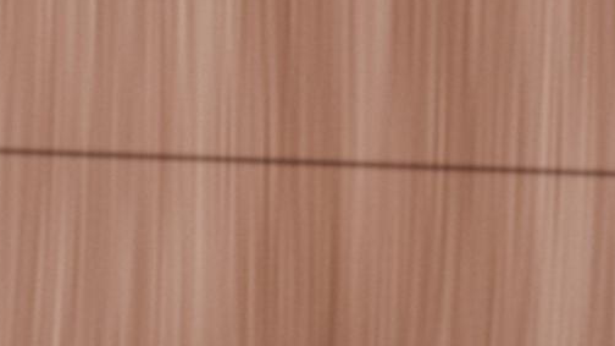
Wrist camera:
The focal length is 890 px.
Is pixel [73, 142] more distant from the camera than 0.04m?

yes

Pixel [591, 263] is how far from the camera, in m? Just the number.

0.091

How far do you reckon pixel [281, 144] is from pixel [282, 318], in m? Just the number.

0.018

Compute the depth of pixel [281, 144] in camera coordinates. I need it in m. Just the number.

0.091

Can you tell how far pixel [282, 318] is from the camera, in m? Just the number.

0.091

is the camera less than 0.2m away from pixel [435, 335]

yes

